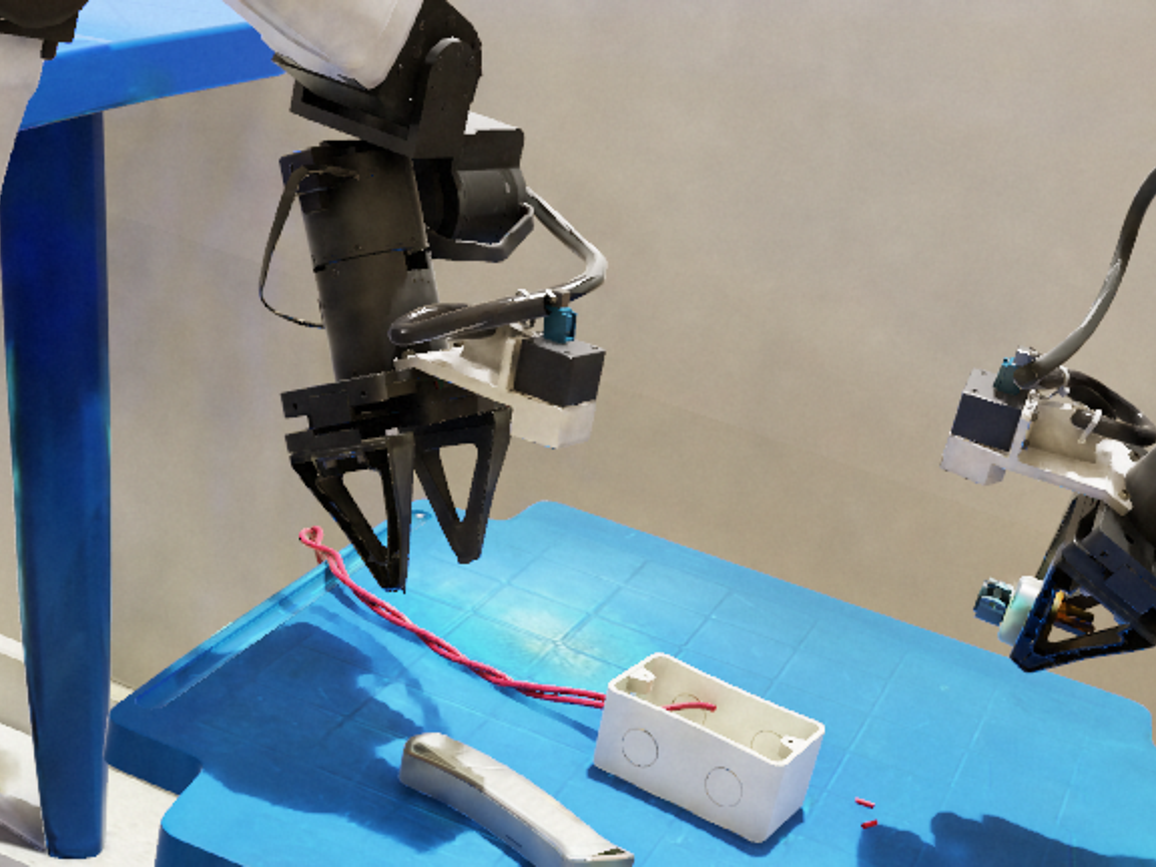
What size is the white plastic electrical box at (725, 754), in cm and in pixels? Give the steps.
Actual span ~ 11.1 cm
Edge pixels: (604, 701), (806, 791)
Apparent span = sqrt((806 - 604)**2 + (791 - 701)**2) = 221 px
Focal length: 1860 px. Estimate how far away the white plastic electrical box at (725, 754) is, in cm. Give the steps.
Depth = focal length * actual span / apparent span = 1860 * 11.1 / 221 = 93.4 cm
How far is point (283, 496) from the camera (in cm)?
158.4
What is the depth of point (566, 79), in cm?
140.7
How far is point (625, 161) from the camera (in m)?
1.408
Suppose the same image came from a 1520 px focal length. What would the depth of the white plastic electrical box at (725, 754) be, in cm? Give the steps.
Depth = focal length * actual span / apparent span = 1520 * 11.1 / 221 = 76.3 cm
